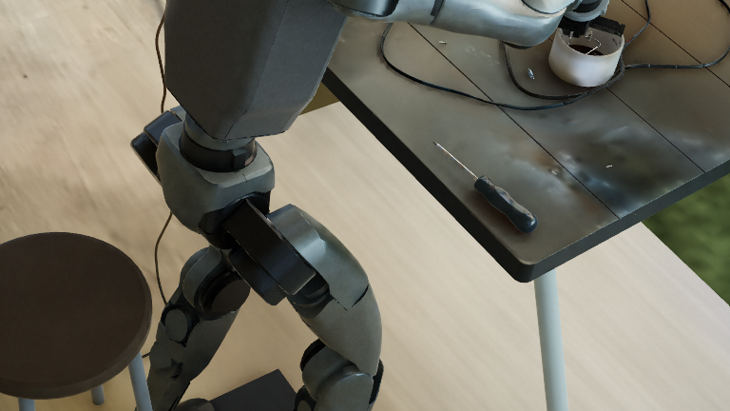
From where the picture was taken, the dark handled screwdriver seen at (x=509, y=209) is about 1.49 m away.
Looking through the camera, pixel (x=243, y=210) is about 1.58 m away.
In the depth comparison of pixel (x=172, y=307) and pixel (x=266, y=273), the closer one is pixel (x=266, y=273).
Measured from the camera, pixel (x=528, y=74) is 1.68 m away.
The segment joining pixel (x=266, y=273) and the dark handled screwdriver seen at (x=509, y=209) has a length of 0.30 m.
A string stretched from pixel (x=528, y=74) to pixel (x=50, y=376) would measure 0.74 m.
Taking depth into account, pixel (x=682, y=207) and pixel (x=232, y=150) are 1.53 m apart.
Measured from the camera, pixel (x=232, y=150) is 1.55 m away.
